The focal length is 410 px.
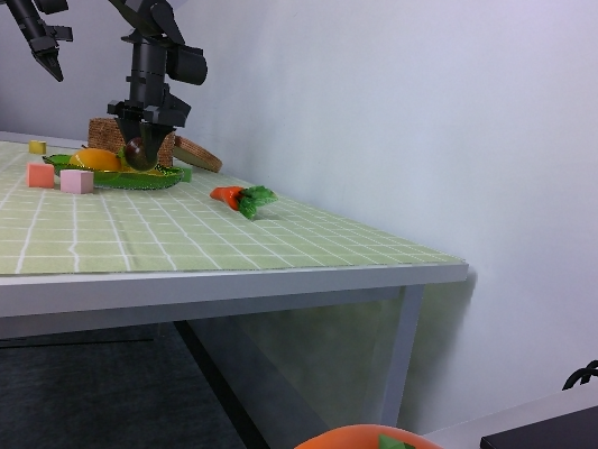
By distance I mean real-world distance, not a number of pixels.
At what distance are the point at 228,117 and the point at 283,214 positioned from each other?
0.797 meters

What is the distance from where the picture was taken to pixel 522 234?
0.522 meters

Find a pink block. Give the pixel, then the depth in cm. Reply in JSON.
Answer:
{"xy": [71, 185], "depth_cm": 63.6}

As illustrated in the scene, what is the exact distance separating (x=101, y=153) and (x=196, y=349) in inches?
41.45

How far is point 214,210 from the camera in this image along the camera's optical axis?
665 millimetres

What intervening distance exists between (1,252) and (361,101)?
0.647m

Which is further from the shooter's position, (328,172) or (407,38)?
(328,172)

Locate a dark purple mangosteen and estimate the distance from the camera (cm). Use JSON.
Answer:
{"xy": [139, 163], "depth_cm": 74.8}

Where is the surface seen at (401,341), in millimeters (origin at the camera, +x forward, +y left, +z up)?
(580, -146, -168)

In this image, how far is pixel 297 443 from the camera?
97.3cm

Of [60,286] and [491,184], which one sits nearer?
[60,286]

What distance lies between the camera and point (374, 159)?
767 millimetres

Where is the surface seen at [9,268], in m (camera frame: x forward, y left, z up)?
(0.309, 0.217, -0.033)

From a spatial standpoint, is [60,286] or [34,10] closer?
[60,286]

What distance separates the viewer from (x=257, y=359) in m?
1.168

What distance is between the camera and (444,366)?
2.032 feet

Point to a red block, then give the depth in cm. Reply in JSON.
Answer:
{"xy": [43, 176], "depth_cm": 64.8}

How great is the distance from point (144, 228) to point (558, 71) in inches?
21.03

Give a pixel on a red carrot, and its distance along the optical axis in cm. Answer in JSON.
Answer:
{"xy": [245, 200], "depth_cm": 65.9}

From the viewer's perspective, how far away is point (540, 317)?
50.0cm

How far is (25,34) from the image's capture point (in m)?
1.050
